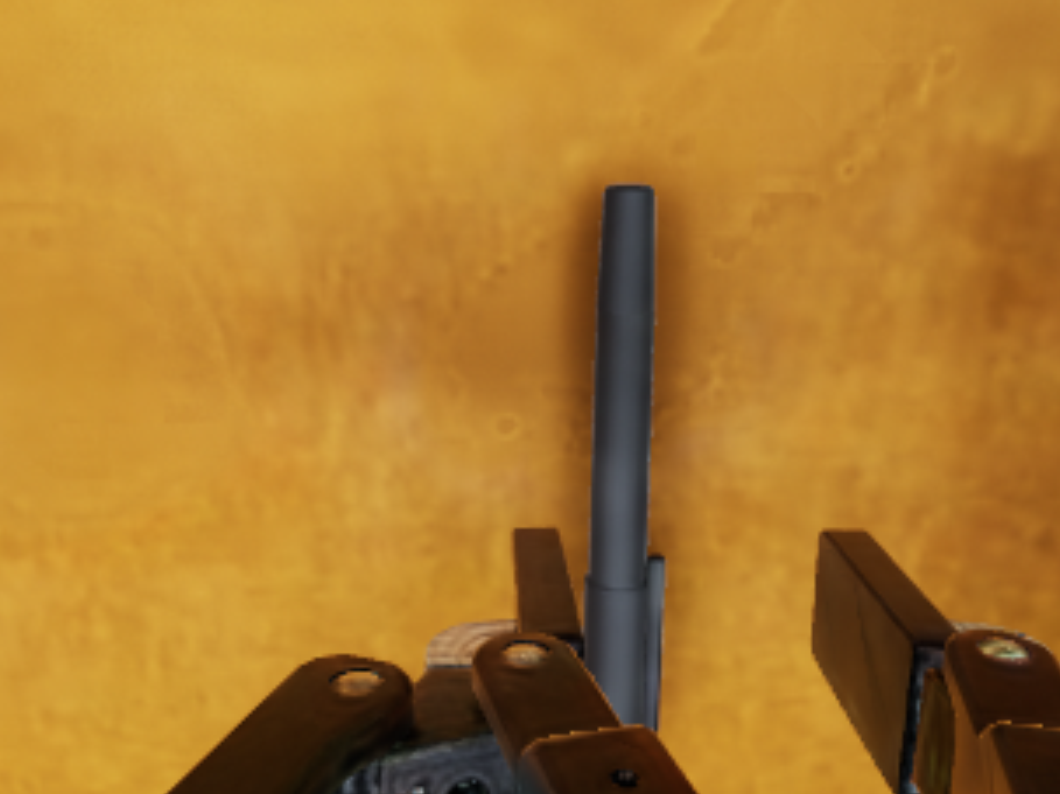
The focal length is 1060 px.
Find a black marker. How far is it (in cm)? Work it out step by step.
Location: (627, 407)
Endpoints: (616, 590), (629, 182)
Apparent span = sqrt((629 - 616)^2 + (590 - 182)^2) = 408 px
Real span: about 8.6 cm
Distance from the camera = focal length * real span / apparent span = 1060 * 8.6 / 408 = 22.3 cm
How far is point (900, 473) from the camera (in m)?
0.235
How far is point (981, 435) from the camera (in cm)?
23.2
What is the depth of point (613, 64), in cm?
21.3
